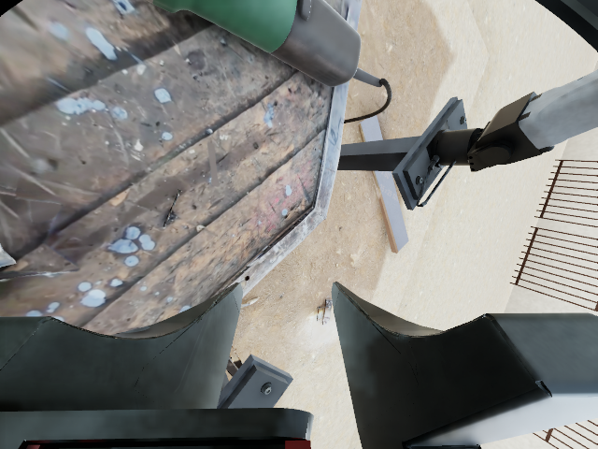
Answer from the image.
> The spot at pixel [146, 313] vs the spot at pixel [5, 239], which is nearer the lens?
the spot at pixel [5, 239]
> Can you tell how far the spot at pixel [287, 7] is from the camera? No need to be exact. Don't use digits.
eight inches
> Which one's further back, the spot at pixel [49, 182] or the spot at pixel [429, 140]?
the spot at pixel [429, 140]
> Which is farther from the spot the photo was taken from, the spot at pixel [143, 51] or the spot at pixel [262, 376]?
the spot at pixel [262, 376]
